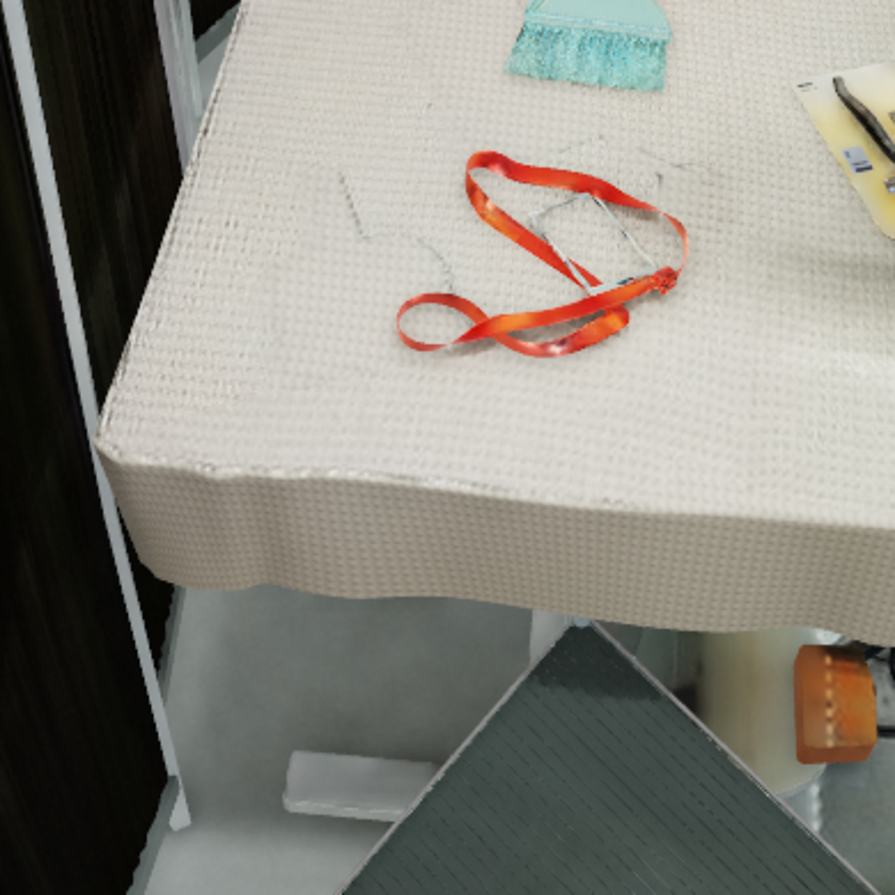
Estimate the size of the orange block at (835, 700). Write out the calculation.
Real size ≈ 12.1 cm
Endpoints: (835, 645), (835, 761)
Apparent size = 761 - 645 = 116 px
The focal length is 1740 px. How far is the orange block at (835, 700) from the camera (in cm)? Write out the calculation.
Depth = focal length × real size / apparent size = 1740 × 12.1 / 116 = 181.5 cm
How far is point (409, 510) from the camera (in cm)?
111.9
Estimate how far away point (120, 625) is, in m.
1.36
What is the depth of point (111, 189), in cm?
131.7
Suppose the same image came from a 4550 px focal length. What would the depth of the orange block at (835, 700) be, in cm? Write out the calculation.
Depth = focal length × real size / apparent size = 4550 × 12.1 / 116 = 474.6 cm
